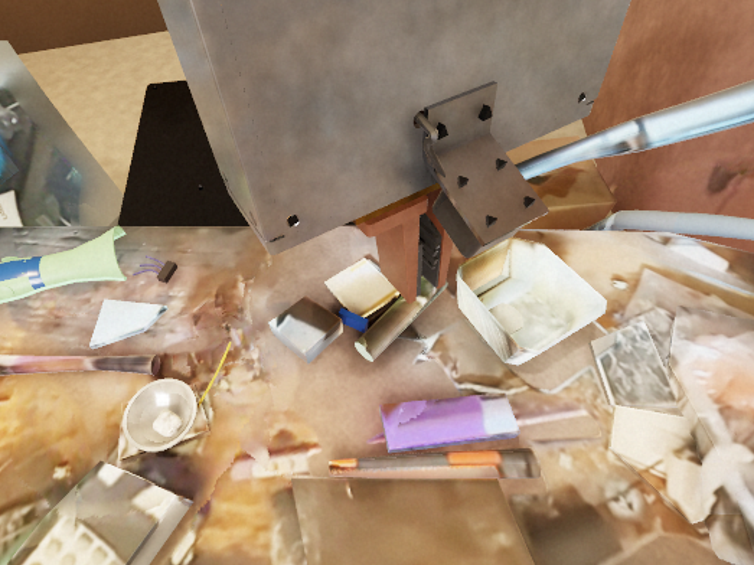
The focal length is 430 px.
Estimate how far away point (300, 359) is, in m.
0.252
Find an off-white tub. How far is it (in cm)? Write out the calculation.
Pixel: (545, 307)
Endpoints: (473, 325), (568, 266)
Span in the image = sqrt((568 - 473)**2 + (325 - 266)**2) = 112 px
True span ~ 6.2 cm
Distance from the camera = focal length * true span / span in the image = 430 * 6.2 / 112 = 23.8 cm
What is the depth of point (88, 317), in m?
0.272
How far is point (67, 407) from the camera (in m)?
0.241
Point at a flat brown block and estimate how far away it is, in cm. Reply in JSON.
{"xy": [453, 534], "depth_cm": 19.2}
